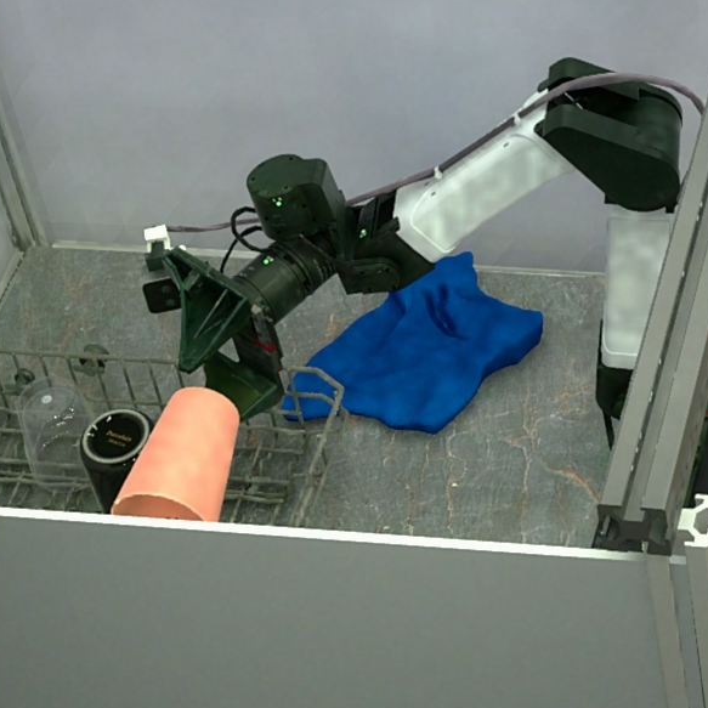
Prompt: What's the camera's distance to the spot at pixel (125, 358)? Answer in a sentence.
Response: It's roughly 257 cm from the lens.

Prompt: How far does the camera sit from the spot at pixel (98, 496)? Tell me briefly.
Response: About 247 cm from the camera.

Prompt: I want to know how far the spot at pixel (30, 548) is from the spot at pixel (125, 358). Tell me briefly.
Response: Around 132 cm, point to point.

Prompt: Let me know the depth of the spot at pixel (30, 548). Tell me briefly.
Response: 126 cm from the camera.

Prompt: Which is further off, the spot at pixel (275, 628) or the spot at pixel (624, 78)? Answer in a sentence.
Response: My answer is the spot at pixel (624, 78).

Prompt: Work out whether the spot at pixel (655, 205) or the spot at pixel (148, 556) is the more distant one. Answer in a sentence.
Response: My answer is the spot at pixel (655, 205).

